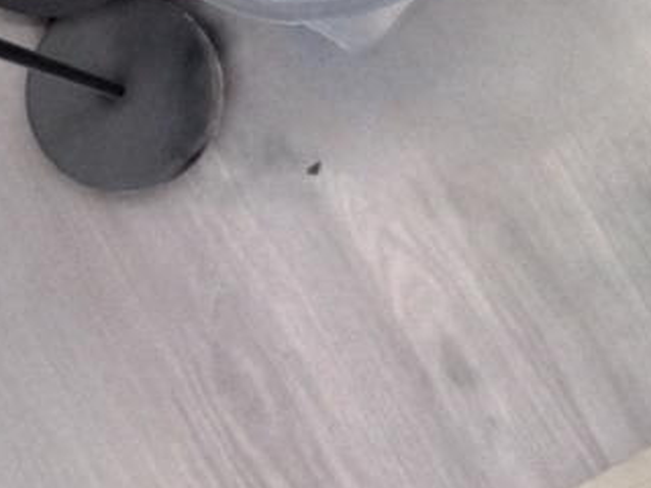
the spot at 49,62 distance to camera	20.9 inches
viewer distance to the spot at 229,333	25.1 inches
sensor-to-spot at 39,47 distance	25.2 inches
the spot at 354,94 distance from viewpoint	24.5 inches
direct distance the spot at 354,94–the spot at 574,329	7.1 inches
